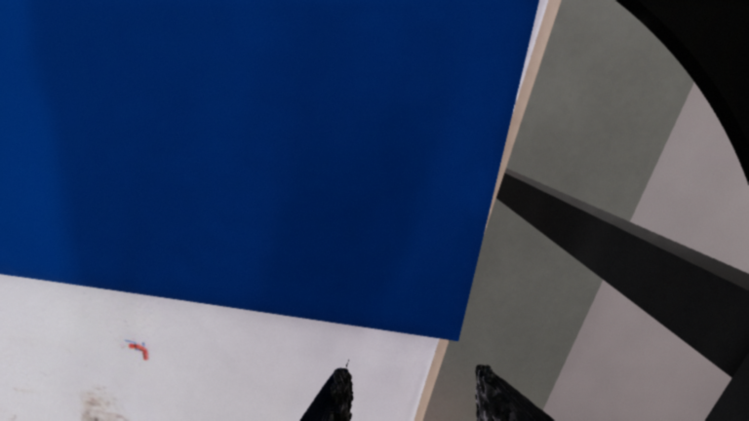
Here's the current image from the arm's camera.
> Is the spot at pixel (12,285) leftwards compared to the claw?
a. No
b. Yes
b
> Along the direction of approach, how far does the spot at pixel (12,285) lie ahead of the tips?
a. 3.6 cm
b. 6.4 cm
b
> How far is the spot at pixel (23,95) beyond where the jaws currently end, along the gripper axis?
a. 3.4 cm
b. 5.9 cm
b
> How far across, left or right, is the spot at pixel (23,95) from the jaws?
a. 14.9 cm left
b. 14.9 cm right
a
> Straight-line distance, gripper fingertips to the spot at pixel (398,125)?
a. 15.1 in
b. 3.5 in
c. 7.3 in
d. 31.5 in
b
